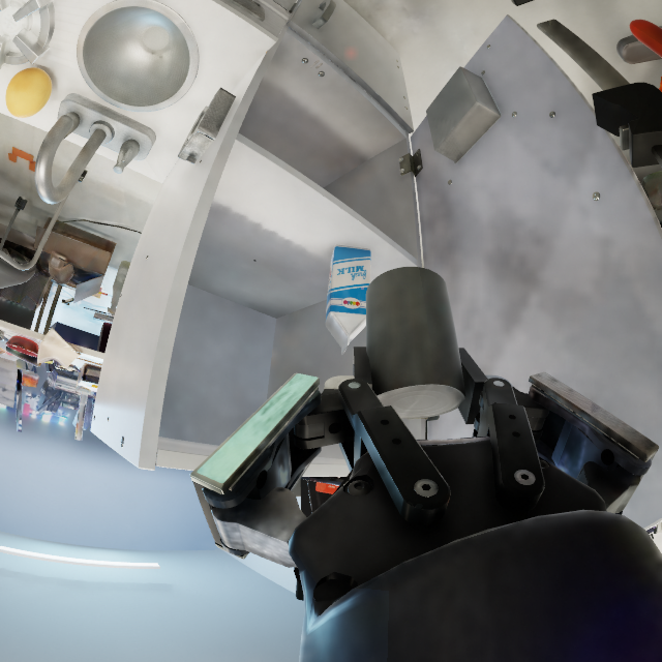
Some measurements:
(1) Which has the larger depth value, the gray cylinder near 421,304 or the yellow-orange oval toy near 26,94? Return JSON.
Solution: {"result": "yellow-orange oval toy"}
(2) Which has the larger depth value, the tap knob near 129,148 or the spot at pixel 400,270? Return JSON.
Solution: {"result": "tap knob near 129,148"}
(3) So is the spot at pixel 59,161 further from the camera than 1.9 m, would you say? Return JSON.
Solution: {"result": false}
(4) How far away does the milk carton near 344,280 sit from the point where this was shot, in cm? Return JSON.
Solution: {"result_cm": 32.8}
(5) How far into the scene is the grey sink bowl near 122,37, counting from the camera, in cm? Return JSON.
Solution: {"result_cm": 24.9}
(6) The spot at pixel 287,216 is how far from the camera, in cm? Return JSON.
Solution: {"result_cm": 30.4}
